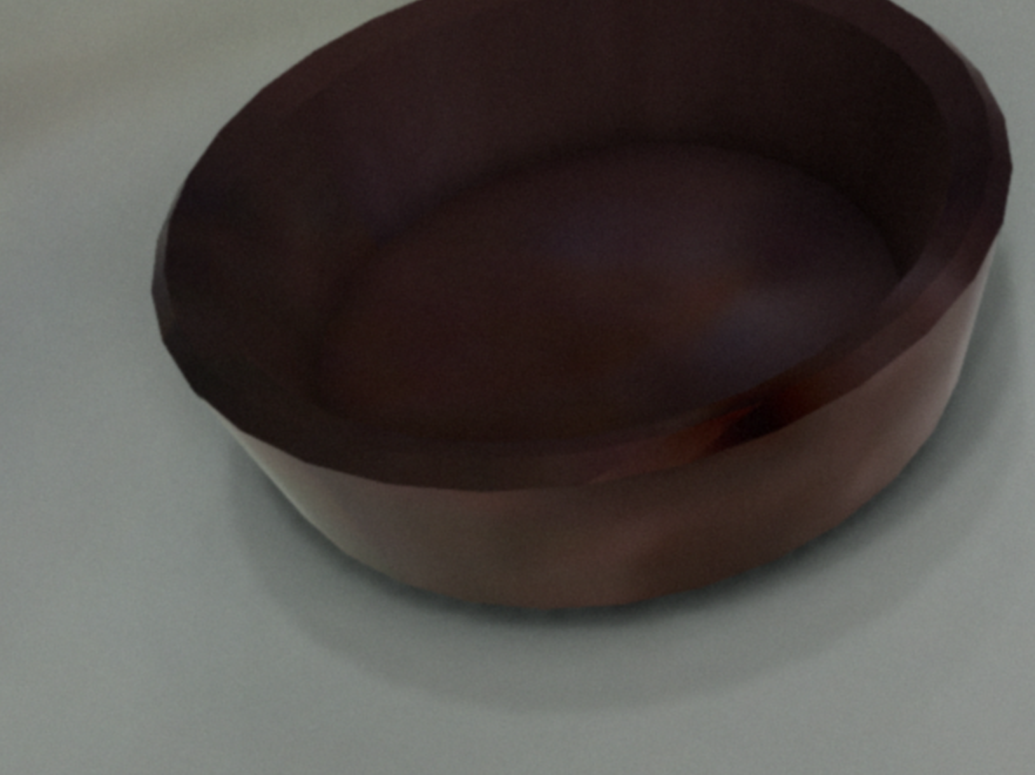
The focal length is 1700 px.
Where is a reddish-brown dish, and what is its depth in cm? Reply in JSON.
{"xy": [469, 354], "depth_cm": 19.0}
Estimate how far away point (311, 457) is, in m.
0.15
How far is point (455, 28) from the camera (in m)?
0.20
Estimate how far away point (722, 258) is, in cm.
19.6
